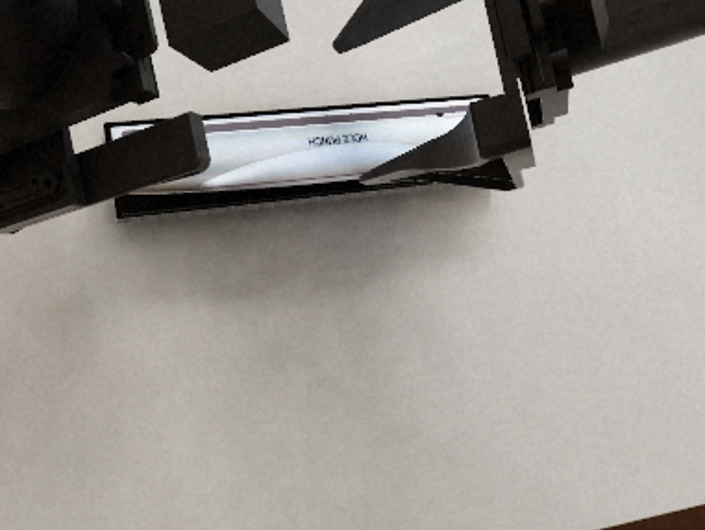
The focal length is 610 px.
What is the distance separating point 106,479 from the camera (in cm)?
31.6

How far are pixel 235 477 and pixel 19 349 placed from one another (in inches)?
5.58

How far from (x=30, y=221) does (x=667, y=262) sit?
1.414 feet

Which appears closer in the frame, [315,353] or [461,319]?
[315,353]

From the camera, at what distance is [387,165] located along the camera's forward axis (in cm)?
31.5

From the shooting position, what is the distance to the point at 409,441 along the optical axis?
0.387 metres

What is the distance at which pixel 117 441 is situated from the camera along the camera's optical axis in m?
0.321

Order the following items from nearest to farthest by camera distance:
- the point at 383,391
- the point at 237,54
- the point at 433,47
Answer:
the point at 237,54 → the point at 383,391 → the point at 433,47

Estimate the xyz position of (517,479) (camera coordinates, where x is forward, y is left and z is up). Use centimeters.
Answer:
(41.1, -10.0, -13.6)

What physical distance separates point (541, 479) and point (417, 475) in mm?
86

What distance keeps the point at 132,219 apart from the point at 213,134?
0.222ft

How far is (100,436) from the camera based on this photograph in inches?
12.53

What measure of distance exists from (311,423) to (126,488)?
0.371 ft

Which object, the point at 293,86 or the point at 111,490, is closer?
the point at 111,490

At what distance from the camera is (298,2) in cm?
41.0

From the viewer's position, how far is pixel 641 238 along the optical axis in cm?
48.0

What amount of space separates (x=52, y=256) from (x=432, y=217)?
0.787 ft

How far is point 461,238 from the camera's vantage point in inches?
16.76

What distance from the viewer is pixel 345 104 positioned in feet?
1.292

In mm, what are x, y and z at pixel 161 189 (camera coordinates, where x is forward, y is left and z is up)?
(312, 101, 39)

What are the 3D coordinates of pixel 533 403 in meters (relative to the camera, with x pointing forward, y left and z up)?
(0.425, -0.113, -0.090)

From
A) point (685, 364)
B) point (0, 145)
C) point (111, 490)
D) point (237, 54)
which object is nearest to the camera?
point (237, 54)

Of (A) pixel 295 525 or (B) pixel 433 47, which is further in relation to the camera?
(B) pixel 433 47
